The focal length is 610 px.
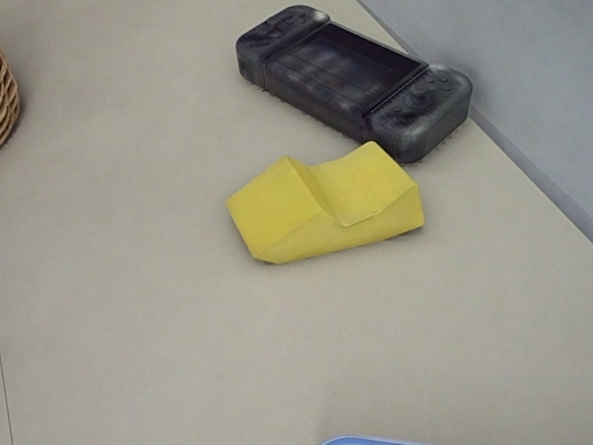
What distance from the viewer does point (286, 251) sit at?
0.416 metres

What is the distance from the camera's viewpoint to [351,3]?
2.091ft

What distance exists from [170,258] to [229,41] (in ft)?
0.881

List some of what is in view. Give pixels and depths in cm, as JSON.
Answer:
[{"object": "yellow block", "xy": [340, 193], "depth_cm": 41.9}, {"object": "black handheld game console", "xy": [373, 90], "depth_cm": 48.7}]

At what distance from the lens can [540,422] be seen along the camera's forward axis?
343 millimetres

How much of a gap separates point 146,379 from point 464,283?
212 millimetres

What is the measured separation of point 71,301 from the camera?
413 millimetres

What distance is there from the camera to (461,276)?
16.07 inches

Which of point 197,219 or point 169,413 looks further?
point 197,219

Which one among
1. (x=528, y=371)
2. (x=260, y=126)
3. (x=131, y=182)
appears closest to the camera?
(x=528, y=371)

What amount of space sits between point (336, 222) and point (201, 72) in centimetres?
24.5

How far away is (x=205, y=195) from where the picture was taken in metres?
0.470

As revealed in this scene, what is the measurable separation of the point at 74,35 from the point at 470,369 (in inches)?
20.04

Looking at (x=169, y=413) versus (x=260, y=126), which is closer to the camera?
(x=169, y=413)

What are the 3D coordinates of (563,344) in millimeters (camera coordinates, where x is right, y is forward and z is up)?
(161, 372, -73)

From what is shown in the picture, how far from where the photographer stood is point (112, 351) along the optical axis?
38.7 centimetres

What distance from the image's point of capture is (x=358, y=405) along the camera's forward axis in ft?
1.164

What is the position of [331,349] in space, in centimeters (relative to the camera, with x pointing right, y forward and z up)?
(2.2, 37.9, -7.8)
